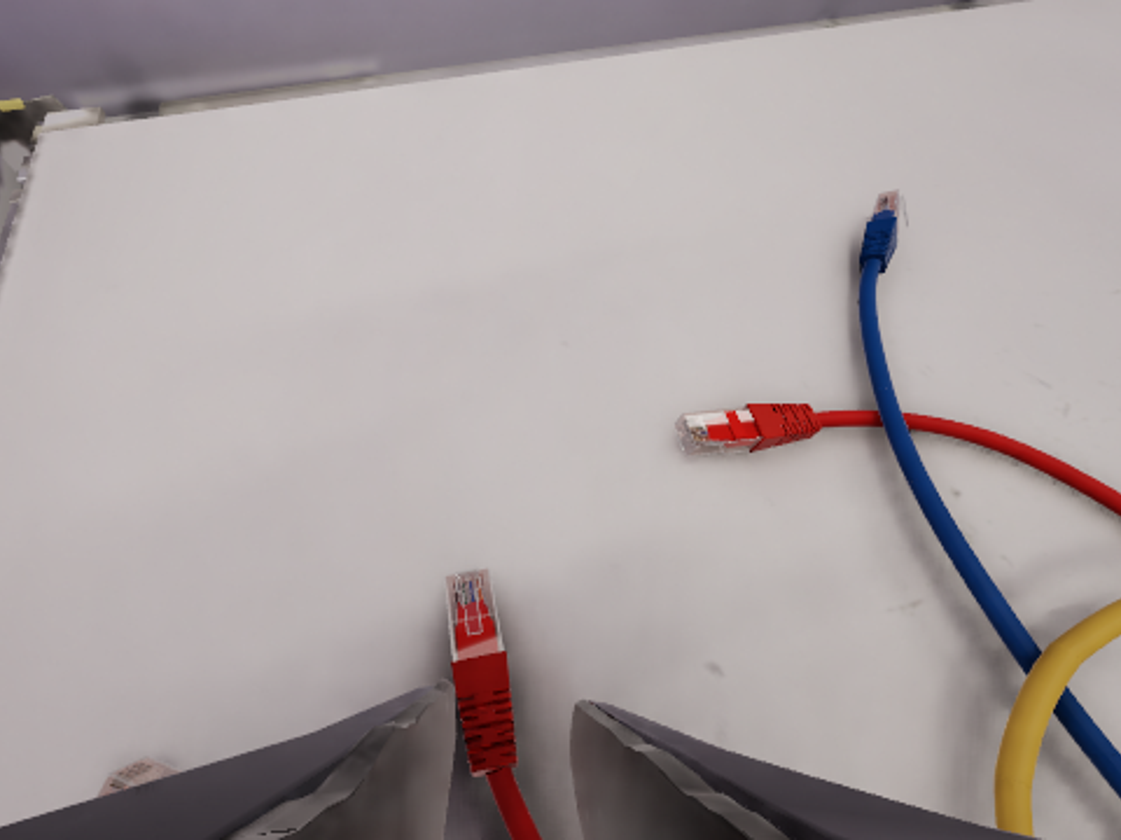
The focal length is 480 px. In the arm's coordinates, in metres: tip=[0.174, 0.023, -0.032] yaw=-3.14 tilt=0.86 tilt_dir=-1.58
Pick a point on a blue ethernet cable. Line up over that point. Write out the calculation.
Blue ethernet cable: at (1024, 656)
Spot straight below the gripper: (506, 685)
Offset right in the image ≈ 0.120 m
Offset up in the image ≈ 0.006 m
Image right, in the arm's axes = (cos(yaw), sin(yaw)) = (cos(-3.14), sin(-3.14)) = (-1.000, -0.002)
Image up, in the arm's axes = (-sin(yaw), cos(yaw)) = (0.002, -1.000)
Move = offset right × image right + offset up × image up = 0.120 × (-1.000, -0.002) + 0.006 × (0.002, -1.000) = (-0.120, -0.006) m
New position = tip + move = (0.174, 0.023) + (-0.120, -0.006) = (0.054, 0.017) m
Length of the move = √((-0.120)² + (-0.006)²) = 0.120 m
Lined up already (within 0.02 m)? 0.120 ≥ 0.02, so no
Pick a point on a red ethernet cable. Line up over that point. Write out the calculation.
Red ethernet cable: at (1003, 444)
Spot straight below the gripper: (506, 685)
Offset right in the image ≈ 0.154 m
Offset up in the image ≈ 0.066 m
Image right, in the arm's axes = (cos(yaw), sin(yaw)) = (cos(-3.14), sin(-3.14)) = (-1.000, -0.002)
Image up, in the arm's axes = (-sin(yaw), cos(yaw)) = (0.002, -1.000)
Move = offset right × image right + offset up × image up = 0.154 × (-1.000, -0.002) + 0.066 × (0.002, -1.000) = (-0.154, -0.066) m
New position = tip + move = (0.174, 0.023) + (-0.154, -0.066) = (0.020, -0.043) m
Length of the move = √((-0.154)² + (-0.066)²) = 0.168 m
Lined up already (within 0.02 m)? 0.168 ≥ 0.02, so no
